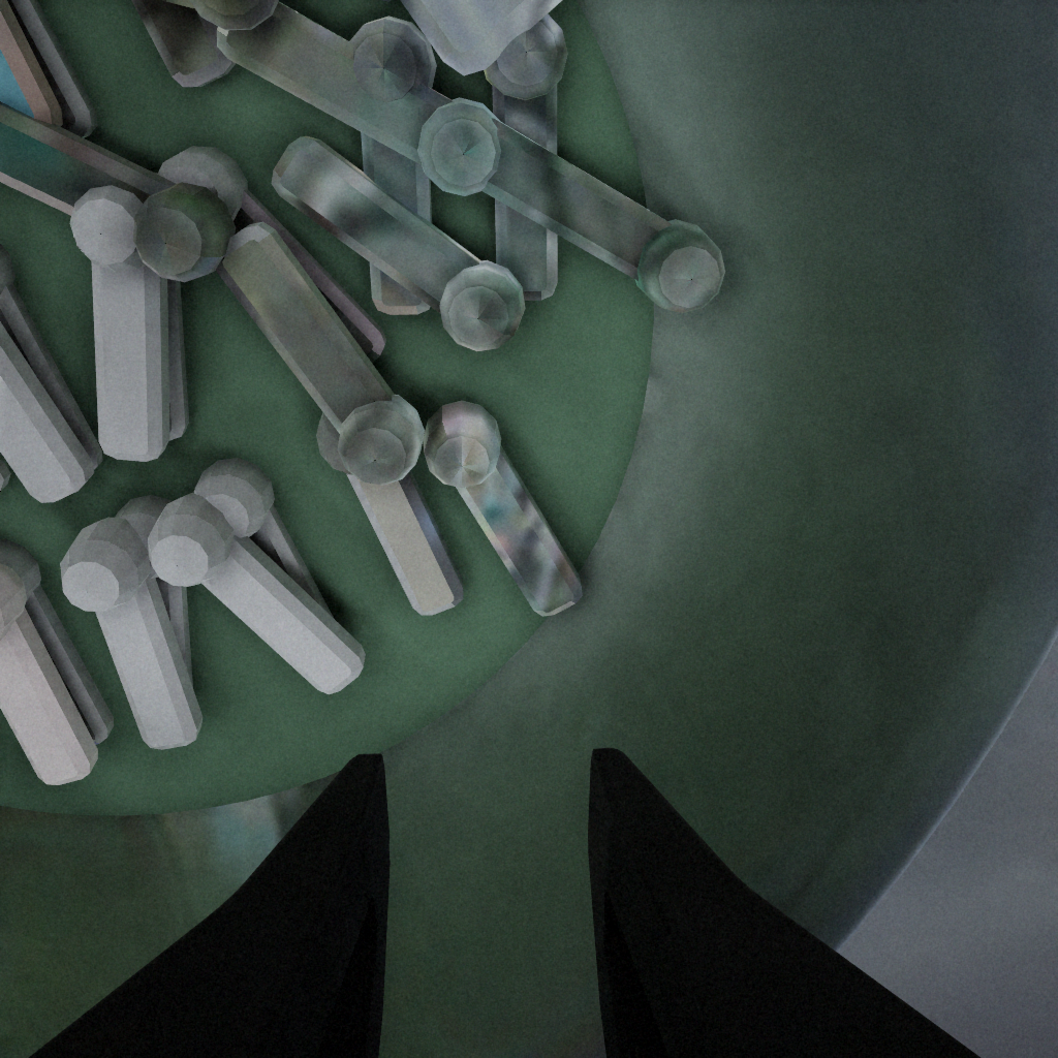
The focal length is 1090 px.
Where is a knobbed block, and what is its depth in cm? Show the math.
Position in the image: (380, 433)
Edges: (243, 228), (404, 475)
Size in pixels = √((404 - 243)² + (475 - 228)²) = 295 px
True size ≈ 4.7 cm
Depth = focal length × true size / size in pixels = 1090 × 4.7 / 295 = 17.4 cm
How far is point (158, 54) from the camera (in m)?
0.182
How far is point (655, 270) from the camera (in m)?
0.172
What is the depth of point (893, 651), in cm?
15.9
